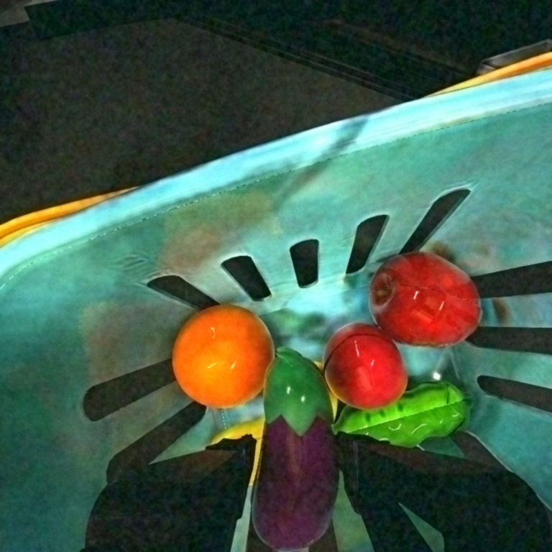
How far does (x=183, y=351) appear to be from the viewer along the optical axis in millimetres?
151

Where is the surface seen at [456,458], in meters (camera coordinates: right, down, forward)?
(0.047, 0.048, 0.075)

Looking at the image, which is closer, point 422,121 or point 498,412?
point 422,121

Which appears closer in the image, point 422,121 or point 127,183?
point 422,121

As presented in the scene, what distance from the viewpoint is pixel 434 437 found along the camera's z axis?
0.179m

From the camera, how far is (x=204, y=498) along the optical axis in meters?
0.066

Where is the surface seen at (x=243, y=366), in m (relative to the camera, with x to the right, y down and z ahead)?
(-0.017, 0.046, 0.146)

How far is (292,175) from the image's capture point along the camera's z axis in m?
0.084

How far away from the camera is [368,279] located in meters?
0.200

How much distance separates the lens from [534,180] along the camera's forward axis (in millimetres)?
109

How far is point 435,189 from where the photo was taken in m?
0.109

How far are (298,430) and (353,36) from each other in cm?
25.1

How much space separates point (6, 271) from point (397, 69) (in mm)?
244

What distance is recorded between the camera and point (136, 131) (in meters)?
0.230

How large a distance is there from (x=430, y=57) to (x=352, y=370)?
8.95 inches

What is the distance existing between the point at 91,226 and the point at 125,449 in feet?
0.637

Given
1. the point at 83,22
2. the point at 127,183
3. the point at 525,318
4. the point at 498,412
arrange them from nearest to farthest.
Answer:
the point at 83,22, the point at 525,318, the point at 498,412, the point at 127,183
